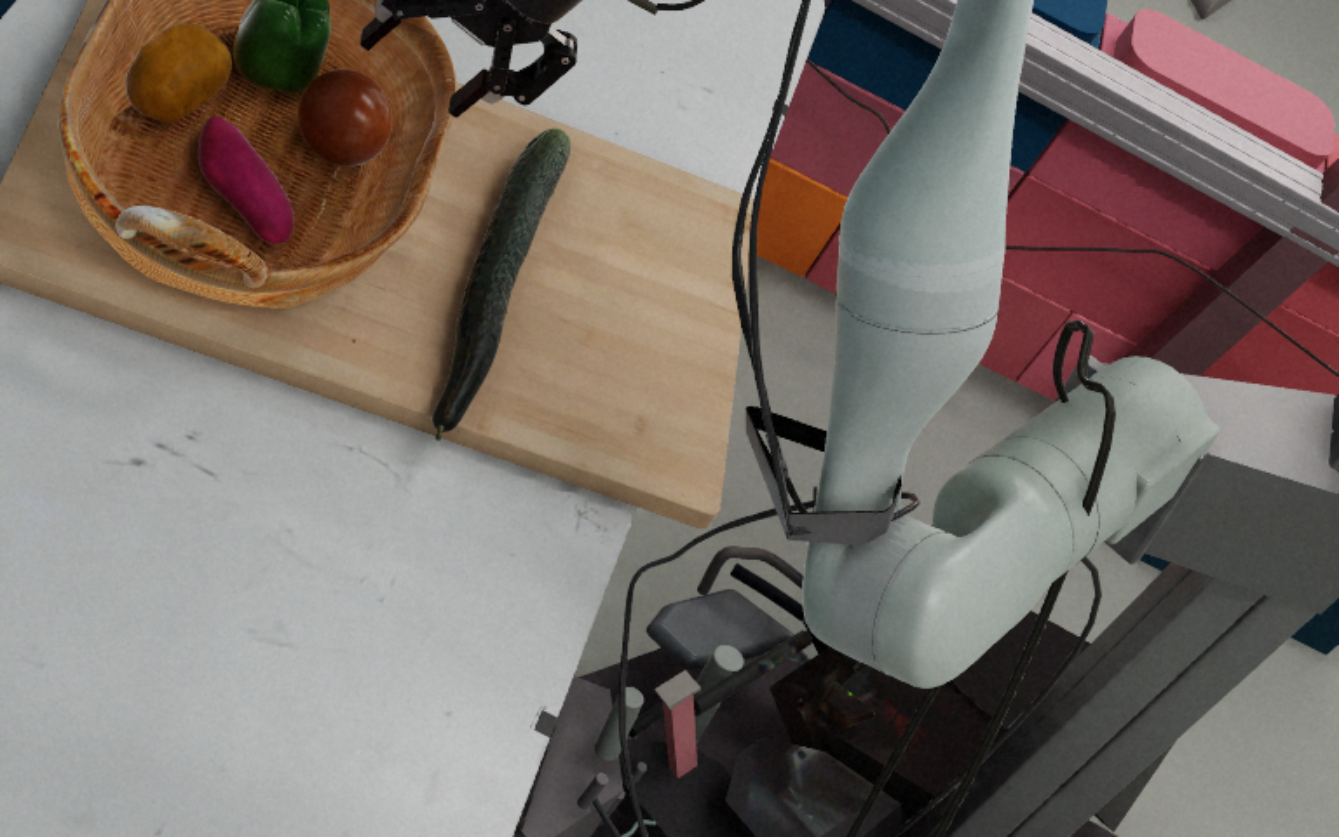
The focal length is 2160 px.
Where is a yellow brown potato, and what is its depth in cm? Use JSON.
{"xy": [164, 63], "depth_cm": 157.7}
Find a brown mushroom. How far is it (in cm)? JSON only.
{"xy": [360, 107], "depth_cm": 161.5}
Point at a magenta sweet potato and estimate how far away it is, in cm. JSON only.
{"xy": [222, 163], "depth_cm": 156.5}
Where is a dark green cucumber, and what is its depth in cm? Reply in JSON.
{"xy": [546, 170], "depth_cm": 170.7}
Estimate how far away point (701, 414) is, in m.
1.661
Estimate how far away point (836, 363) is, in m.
1.226
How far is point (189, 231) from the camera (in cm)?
140.5
